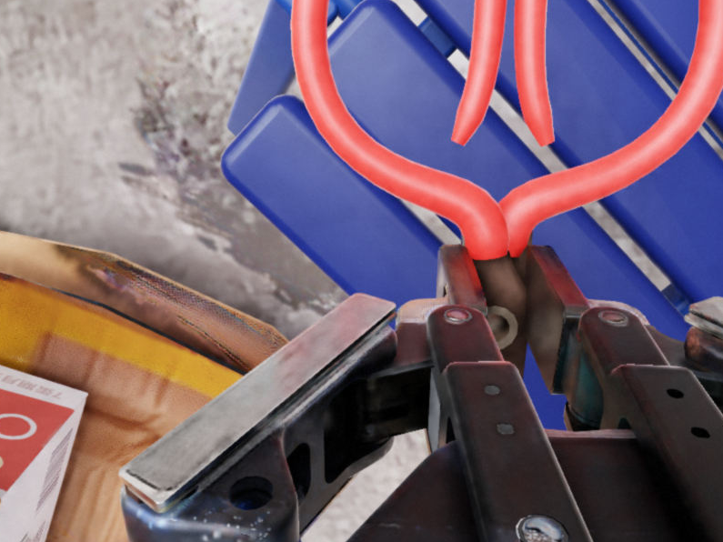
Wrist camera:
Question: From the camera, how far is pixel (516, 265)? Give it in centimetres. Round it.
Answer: I'd say 17 cm.

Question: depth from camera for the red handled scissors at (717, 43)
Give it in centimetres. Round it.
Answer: Estimated at 15 cm.

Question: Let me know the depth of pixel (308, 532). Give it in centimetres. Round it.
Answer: That's 61 cm.

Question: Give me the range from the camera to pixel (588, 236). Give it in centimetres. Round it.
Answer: The camera is 27 cm from pixel (588, 236).

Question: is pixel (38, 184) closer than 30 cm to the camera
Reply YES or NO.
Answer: NO.

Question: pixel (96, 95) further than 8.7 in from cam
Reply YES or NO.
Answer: YES.

